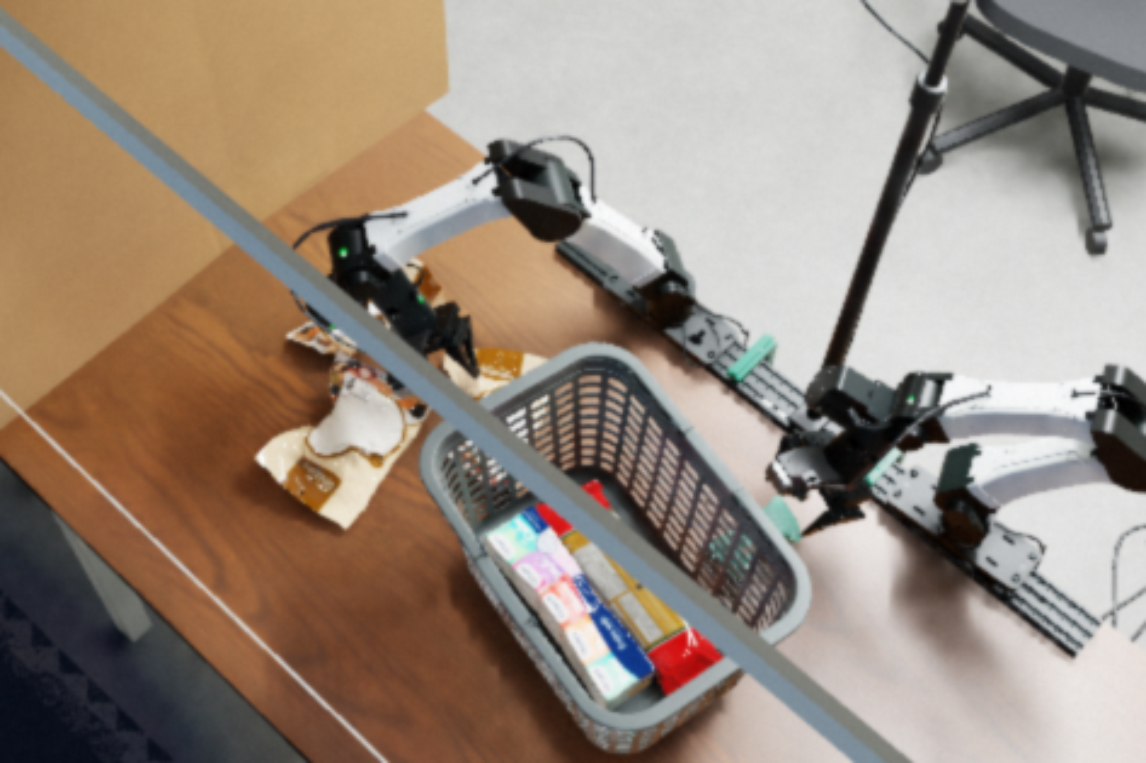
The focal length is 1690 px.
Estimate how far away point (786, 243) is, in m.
3.37
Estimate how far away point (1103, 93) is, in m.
3.41
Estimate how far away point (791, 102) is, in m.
3.56
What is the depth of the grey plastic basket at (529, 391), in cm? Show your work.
Real size ≈ 41.6 cm
Edge pixels: (540, 366), (811, 590)
Apparent size = √((811 - 540)² + (590 - 366)²) = 352 px
Depth = focal length · real size / apparent size = 1690 · 41.6 / 352 = 199.7 cm
